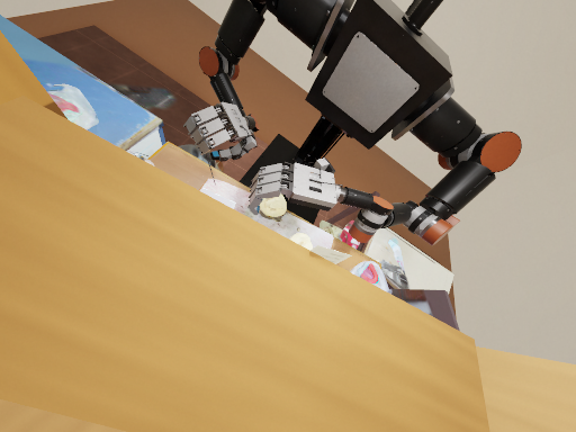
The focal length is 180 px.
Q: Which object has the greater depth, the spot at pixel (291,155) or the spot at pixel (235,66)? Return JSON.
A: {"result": "spot at pixel (291,155)"}
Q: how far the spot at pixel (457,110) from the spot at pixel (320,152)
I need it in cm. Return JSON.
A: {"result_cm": 66.3}
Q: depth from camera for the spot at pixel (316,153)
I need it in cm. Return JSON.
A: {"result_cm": 114.7}
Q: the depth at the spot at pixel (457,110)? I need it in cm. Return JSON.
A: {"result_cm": 55.5}
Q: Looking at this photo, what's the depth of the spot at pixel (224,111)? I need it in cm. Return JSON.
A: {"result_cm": 50.7}
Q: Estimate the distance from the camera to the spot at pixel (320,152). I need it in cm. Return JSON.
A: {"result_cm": 113.1}
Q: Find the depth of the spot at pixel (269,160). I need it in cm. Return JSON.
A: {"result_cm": 118.6}
